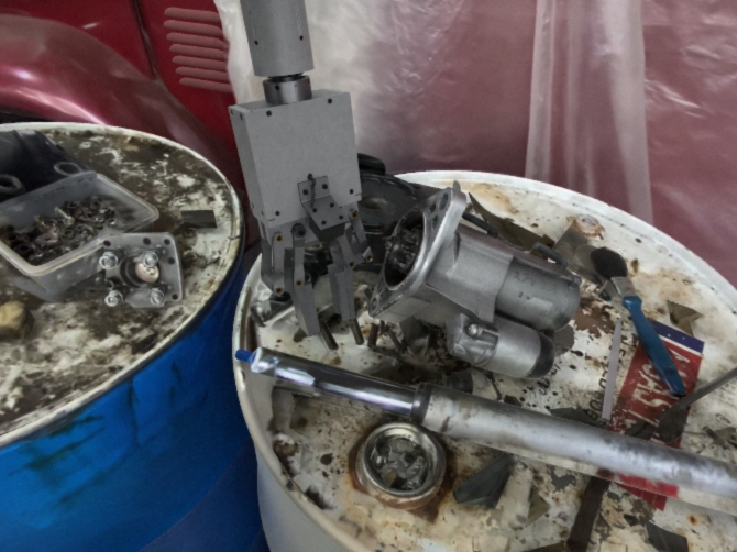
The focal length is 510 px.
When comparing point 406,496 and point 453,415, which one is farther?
point 453,415

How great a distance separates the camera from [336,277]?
0.505m

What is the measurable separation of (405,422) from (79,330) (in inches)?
13.58

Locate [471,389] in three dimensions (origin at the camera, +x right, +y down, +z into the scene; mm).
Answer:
(98, 108, 482)

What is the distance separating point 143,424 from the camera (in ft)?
1.768

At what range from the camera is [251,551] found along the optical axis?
0.959 m

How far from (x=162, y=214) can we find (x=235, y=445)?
335 mm

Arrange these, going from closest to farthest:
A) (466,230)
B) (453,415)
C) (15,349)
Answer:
(453,415), (466,230), (15,349)

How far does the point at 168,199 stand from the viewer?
71.3cm

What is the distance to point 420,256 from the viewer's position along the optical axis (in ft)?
1.438

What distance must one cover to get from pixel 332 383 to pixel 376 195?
25.3cm

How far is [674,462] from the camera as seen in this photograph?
40.7 cm

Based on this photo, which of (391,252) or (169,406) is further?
(169,406)

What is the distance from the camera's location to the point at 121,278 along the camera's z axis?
0.532 metres

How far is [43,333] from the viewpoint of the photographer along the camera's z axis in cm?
52.9

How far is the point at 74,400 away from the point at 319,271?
0.252 m

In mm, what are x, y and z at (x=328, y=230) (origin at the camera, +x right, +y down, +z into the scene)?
(-32, -37, 420)
